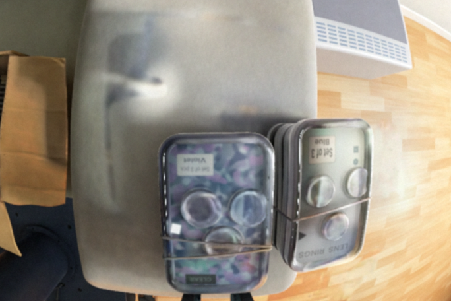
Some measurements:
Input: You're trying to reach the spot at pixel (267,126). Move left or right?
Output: Right, that's it.
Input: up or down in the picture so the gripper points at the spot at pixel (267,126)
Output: Looks like up.
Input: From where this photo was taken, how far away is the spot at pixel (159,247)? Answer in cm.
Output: 16 cm, roughly.
